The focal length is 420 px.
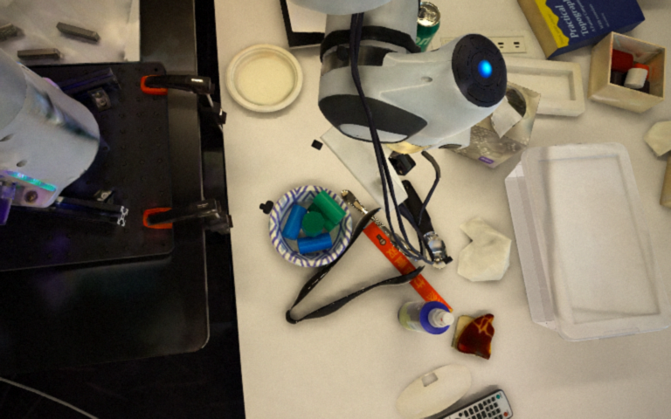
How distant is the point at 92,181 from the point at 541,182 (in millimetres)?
725

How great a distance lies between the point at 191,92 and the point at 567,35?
79.2cm

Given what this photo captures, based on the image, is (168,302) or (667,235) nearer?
(168,302)

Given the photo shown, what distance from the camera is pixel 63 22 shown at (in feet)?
2.180

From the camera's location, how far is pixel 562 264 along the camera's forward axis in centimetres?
70.7

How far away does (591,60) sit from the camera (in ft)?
3.096

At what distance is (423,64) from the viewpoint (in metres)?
0.381

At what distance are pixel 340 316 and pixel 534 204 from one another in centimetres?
39.4

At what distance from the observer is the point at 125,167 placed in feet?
2.041

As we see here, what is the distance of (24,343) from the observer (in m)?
0.568

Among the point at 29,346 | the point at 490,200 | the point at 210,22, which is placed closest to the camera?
the point at 29,346

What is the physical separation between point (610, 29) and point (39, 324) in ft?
3.964

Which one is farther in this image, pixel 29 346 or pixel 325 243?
pixel 325 243

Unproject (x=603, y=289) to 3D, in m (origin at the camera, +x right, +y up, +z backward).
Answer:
(0.450, -0.134, -0.704)

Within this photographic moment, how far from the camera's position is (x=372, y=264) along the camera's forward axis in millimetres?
792

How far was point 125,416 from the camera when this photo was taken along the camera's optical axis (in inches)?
53.22

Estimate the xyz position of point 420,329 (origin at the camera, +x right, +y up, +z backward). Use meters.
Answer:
(0.135, -0.191, -0.664)
